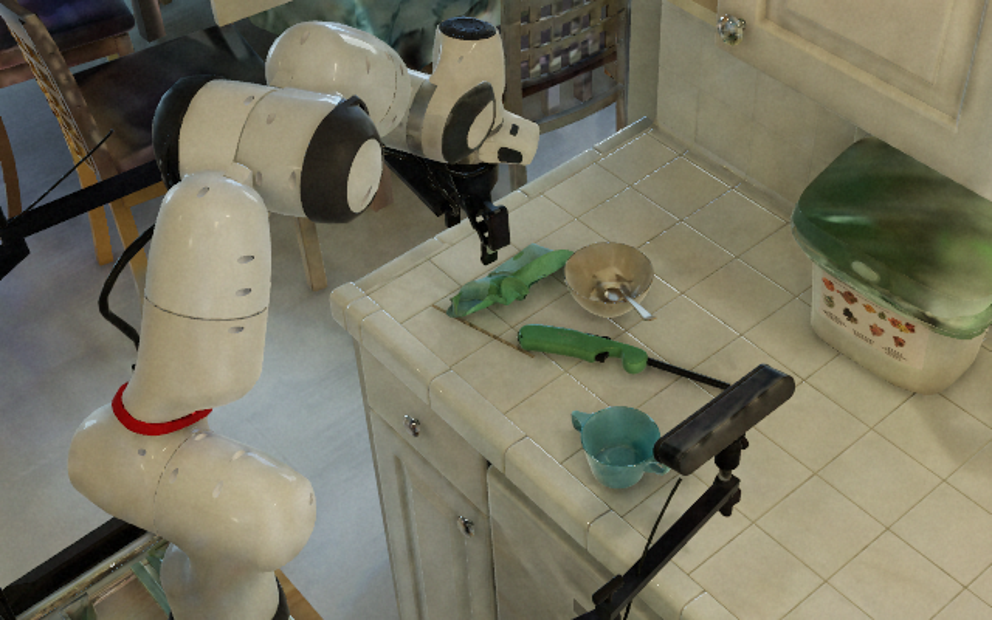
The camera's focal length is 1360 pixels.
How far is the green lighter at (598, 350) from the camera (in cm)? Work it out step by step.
Actual size ≈ 26.2 cm
Endpoints: (517, 332), (706, 375)
Size in the image = √((706 - 517)² + (375 - 332)²) = 194 px
Distance = focal length × actual size / size in the image = 1360 × 26.2 / 194 = 183.7 cm
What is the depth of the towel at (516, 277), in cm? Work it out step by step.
Actual size ≈ 19.7 cm
Endpoints: (451, 317), (563, 249)
Size in the image = √((563 - 451)² + (317 - 249)²) = 131 px
Distance = focal length × actual size / size in the image = 1360 × 19.7 / 131 = 204.5 cm
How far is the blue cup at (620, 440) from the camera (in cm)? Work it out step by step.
Actual size ≈ 9.9 cm
Endpoints: (609, 407), (635, 483)
Size in the image = √((635 - 609)² + (483 - 407)²) = 80 px
Distance = focal length × actual size / size in the image = 1360 × 9.9 / 80 = 168.3 cm
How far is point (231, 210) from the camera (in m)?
1.159
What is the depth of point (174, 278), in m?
1.165
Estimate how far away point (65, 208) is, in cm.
180.9
